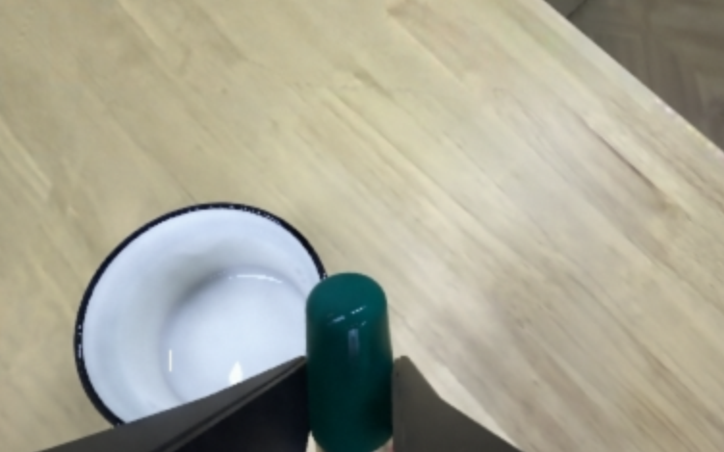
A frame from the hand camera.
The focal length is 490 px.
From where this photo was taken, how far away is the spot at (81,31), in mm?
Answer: 350 mm
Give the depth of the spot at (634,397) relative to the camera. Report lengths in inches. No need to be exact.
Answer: 11 in
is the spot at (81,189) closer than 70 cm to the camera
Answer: Yes
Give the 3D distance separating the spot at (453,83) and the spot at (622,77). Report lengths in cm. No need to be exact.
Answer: 14 cm
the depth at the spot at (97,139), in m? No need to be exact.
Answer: 0.32 m
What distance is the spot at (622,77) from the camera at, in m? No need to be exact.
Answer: 0.36 m
